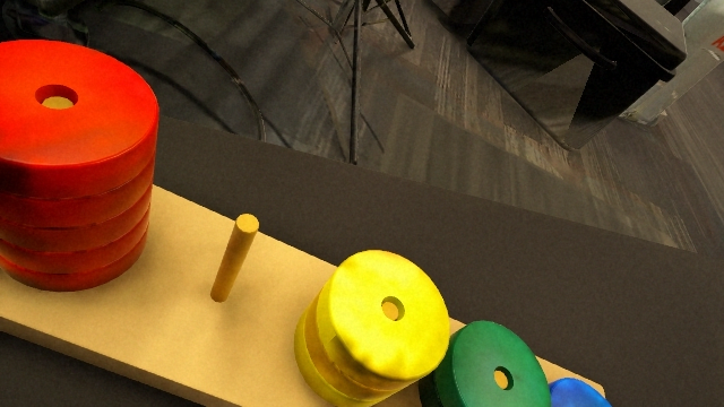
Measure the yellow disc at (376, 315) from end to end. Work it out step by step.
Physical size ≈ 3.5 cm
Opposite edges: (333, 272), (431, 370)
Size in the image = √((431 - 333)² + (370 - 272)²) = 139 px
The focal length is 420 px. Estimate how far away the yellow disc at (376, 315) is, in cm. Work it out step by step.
Depth = focal length × physical size / size in the image = 420 × 3.5 / 139 = 10.6 cm
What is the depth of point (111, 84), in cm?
9.0
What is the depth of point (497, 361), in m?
0.128
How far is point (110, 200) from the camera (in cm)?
8.8
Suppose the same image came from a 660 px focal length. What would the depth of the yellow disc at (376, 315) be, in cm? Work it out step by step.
Depth = focal length × physical size / size in the image = 660 × 3.5 / 139 = 16.6 cm
